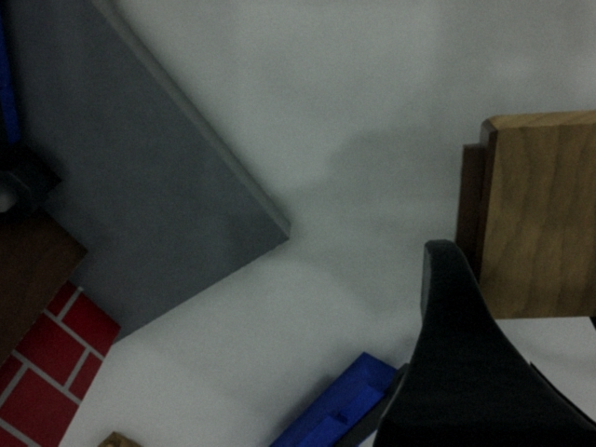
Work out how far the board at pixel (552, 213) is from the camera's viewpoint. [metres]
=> Approx. 0.102 metres.
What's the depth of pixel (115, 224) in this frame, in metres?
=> Approx. 0.141 metres.
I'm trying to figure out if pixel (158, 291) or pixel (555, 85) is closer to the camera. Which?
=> Pixel (555, 85).
